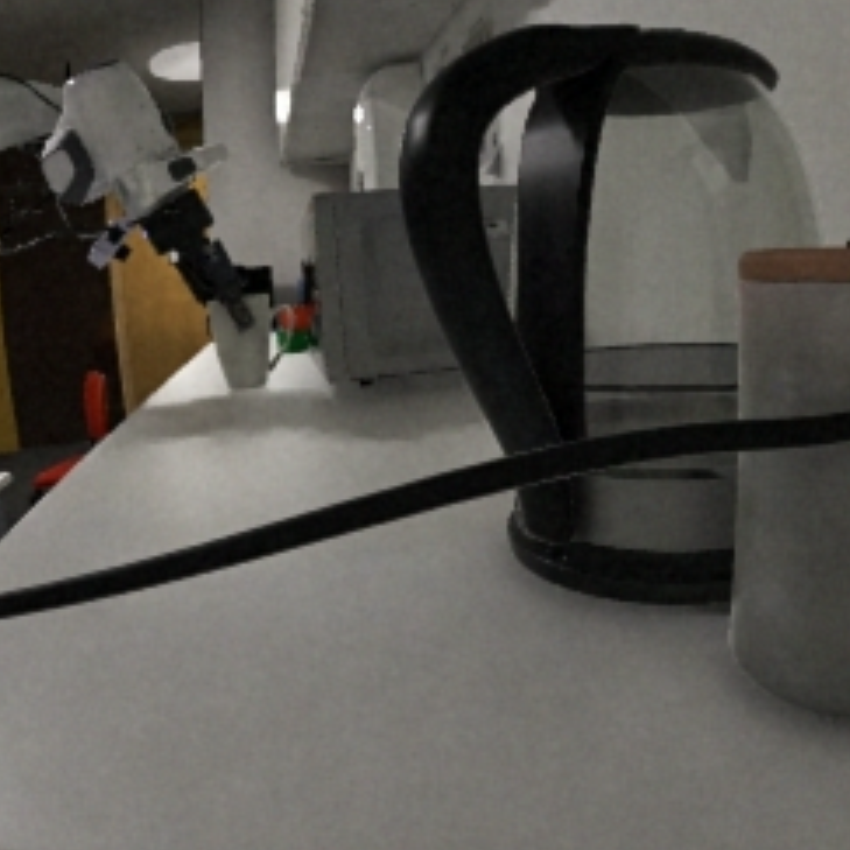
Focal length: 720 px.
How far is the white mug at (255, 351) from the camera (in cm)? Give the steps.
Actual size: about 10.3 cm
Opposite edges: (248, 297), (261, 387)
Size in the image = sqrt((261 - 248)^2 + (387 - 297)^2) = 91 px
Distance = focal length * actual size / size in the image = 720 * 10.3 / 91 = 81.5 cm
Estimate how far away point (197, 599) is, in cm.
30.5
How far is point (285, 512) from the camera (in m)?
0.430
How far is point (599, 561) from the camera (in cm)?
28.5
